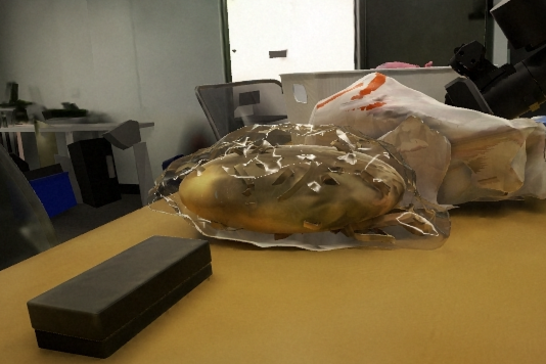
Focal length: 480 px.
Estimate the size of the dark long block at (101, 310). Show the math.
Real size ≈ 12.9 cm
Opposite edges: (37, 344), (210, 254)
Size in pixels = sqrt((210 - 37)^2 + (344 - 254)^2) = 195 px
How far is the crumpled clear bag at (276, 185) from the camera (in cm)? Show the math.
Real size ≈ 23.7 cm
Opposite edges: (154, 183), (416, 189)
Size in pixels = sqrt((416 - 154)^2 + (189 - 183)^2) = 262 px
Distance from the camera = focal length * real size / size in pixels = 480 * 23.7 / 262 = 43.4 cm
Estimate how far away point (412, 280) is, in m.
0.350
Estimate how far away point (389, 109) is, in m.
0.512
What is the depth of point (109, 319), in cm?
26.8
